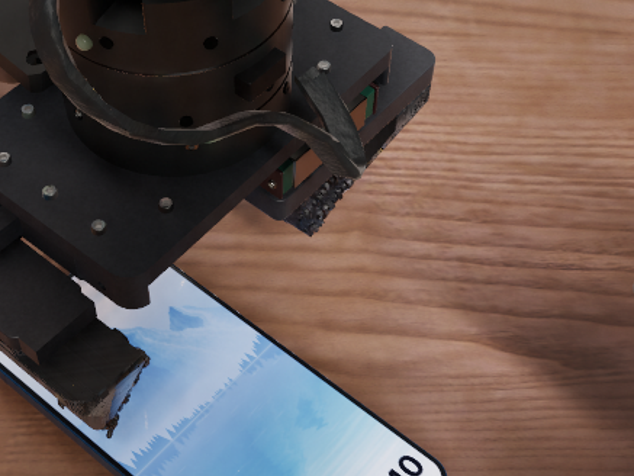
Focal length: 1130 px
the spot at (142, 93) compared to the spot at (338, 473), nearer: spot at (142, 93)
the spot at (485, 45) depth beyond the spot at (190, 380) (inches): 6
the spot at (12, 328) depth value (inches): 10
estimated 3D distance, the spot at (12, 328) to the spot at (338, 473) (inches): 6
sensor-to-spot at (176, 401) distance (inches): 15
